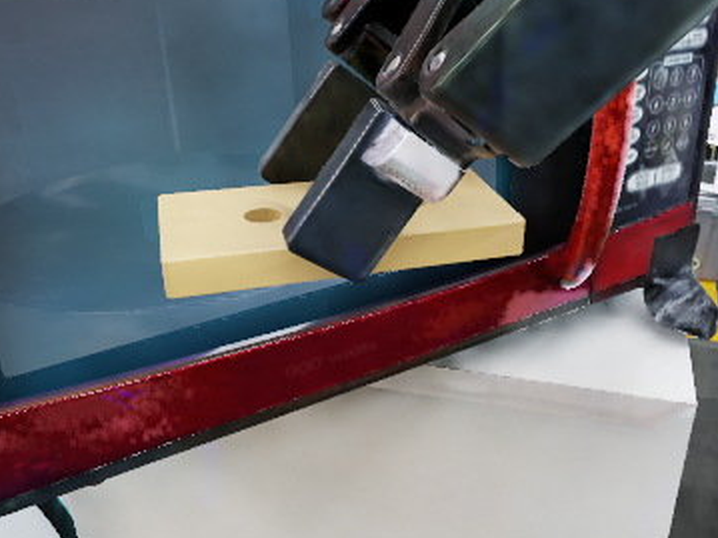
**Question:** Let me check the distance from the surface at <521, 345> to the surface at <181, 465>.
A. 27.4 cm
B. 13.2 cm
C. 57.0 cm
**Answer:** A.

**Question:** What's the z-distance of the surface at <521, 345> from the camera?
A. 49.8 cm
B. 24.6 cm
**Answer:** A.

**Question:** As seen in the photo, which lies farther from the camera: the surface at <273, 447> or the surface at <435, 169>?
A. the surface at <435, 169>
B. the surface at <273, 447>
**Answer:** B.

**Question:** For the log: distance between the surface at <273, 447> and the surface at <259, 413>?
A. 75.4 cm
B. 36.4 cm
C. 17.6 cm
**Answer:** C.

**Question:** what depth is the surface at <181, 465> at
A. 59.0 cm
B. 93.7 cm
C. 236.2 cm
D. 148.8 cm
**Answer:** A.

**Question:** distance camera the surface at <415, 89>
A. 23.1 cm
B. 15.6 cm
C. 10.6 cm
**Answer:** B.

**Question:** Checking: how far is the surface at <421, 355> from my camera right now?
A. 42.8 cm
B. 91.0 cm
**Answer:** A.

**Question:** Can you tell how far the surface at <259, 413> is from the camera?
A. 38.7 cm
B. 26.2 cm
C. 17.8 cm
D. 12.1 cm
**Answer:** A.

